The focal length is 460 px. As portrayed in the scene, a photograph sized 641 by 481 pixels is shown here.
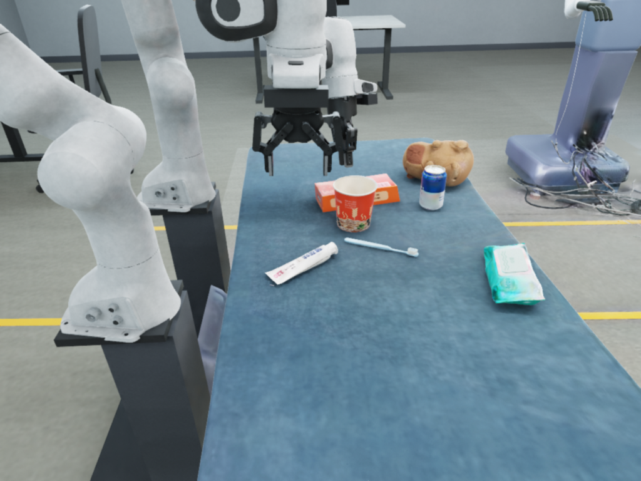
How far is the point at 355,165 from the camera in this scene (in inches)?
61.28

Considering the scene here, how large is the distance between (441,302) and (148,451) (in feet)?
2.466

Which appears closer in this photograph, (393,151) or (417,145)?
(417,145)

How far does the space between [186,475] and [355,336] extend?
2.017ft

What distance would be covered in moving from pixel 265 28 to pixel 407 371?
1.926ft

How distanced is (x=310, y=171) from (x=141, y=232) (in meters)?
0.798

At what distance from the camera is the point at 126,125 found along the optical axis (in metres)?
0.769

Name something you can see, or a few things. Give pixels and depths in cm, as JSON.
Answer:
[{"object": "toothpaste tube", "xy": [289, 267], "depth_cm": 103.5}, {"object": "toothbrush", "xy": [413, 250], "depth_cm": 108.7}, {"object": "noodle cup", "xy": [356, 201], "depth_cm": 113.5}]

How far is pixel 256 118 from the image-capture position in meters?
0.727

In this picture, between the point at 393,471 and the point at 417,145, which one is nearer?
the point at 393,471

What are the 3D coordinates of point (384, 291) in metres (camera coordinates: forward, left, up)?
(0.988, -0.137, -0.109)

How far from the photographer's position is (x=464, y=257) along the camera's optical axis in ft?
3.572

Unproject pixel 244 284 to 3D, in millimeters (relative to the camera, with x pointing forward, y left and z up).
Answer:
(1018, 167, -96)

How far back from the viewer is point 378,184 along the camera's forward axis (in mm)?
1310

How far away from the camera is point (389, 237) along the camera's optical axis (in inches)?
46.04

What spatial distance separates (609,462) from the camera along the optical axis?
2.149ft

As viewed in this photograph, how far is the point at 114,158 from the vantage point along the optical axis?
696mm

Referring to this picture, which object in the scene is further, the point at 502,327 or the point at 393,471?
the point at 502,327
